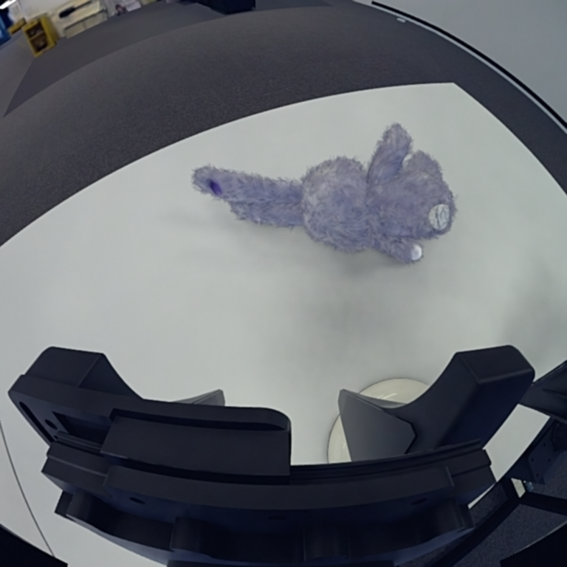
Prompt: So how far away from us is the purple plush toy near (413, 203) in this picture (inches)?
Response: It's 12.4 in away.

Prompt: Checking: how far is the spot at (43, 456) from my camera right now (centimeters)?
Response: The camera is 27.3 cm from the spot at (43, 456).

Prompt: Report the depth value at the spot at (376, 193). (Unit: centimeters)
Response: Roughly 33.2 cm from the viewpoint.

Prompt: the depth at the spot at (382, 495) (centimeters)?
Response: Roughly 2.8 cm.

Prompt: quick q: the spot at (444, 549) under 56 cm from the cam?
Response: no

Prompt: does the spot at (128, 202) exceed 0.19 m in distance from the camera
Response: yes

